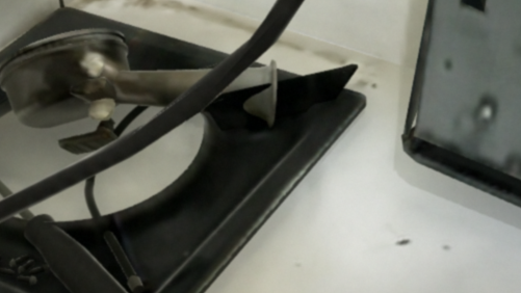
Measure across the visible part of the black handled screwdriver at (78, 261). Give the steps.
Physical span ≈ 1.8 cm
Opposite edges: (60, 280), (89, 252)
Apparent span = √((89 − 60)² + (280 − 252)²) = 40 px
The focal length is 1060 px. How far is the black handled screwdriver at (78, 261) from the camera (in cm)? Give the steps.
Depth = focal length × physical span / apparent span = 1060 × 1.8 / 40 = 47.7 cm
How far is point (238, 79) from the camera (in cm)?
54.7
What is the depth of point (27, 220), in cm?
49.6
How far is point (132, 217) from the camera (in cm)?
49.7
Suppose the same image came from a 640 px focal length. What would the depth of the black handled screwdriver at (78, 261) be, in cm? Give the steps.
Depth = focal length × physical span / apparent span = 640 × 1.8 / 40 = 28.8 cm
